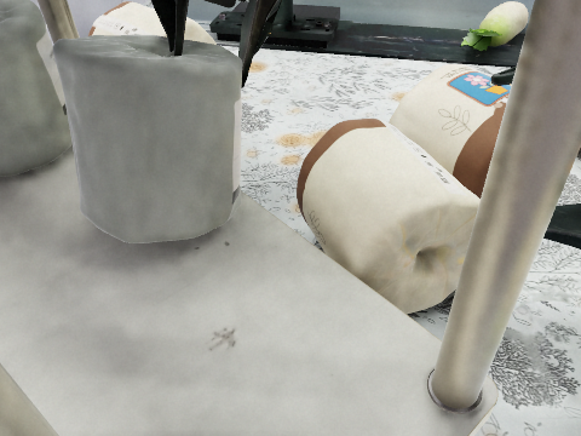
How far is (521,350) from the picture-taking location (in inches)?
13.72

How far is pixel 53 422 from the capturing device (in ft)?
0.846

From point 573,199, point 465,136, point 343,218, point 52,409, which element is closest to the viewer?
point 52,409

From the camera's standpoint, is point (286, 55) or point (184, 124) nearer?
point (184, 124)

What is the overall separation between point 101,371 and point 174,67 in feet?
0.563

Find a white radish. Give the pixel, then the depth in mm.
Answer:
(504, 29), 718 mm

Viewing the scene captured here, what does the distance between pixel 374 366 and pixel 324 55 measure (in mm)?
571

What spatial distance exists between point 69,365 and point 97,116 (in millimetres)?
140

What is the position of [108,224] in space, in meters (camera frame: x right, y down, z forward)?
(-0.112, 0.004, 0.310)

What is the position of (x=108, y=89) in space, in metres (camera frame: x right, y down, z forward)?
(-0.096, -0.068, 0.265)

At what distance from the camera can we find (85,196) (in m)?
0.320

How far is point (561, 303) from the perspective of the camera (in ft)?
1.240

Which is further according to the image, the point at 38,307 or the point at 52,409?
the point at 38,307

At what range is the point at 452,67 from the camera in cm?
45.1

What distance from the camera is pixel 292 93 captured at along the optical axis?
65.1cm

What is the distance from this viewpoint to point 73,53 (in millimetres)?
275

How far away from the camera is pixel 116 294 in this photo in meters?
0.319

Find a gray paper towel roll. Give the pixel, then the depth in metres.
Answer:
(141, 108), 0.270 metres

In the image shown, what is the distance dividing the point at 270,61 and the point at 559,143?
634mm
